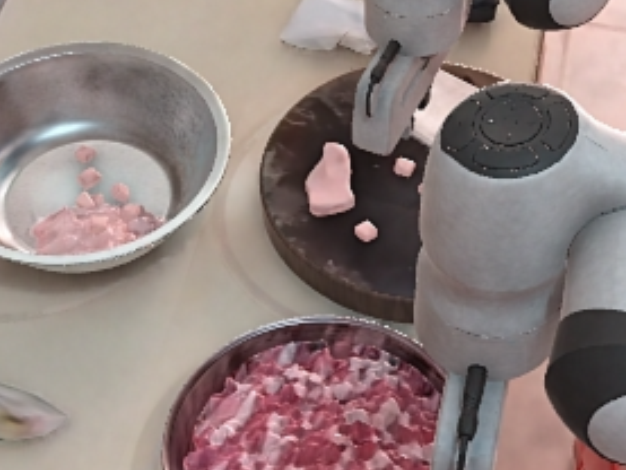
**Which is closest to the camera between point (x=328, y=64) and point (x=342, y=380)? Tell me briefly.**
That's point (x=342, y=380).

**Point (x=258, y=25) vs point (x=75, y=349): is the first one farther from the camera? (yes/no)**
Yes

**Tell me the distance from the viewpoint to point (x=227, y=459). Tell me briefly.**
Point (x=227, y=459) sits about 1.33m away.

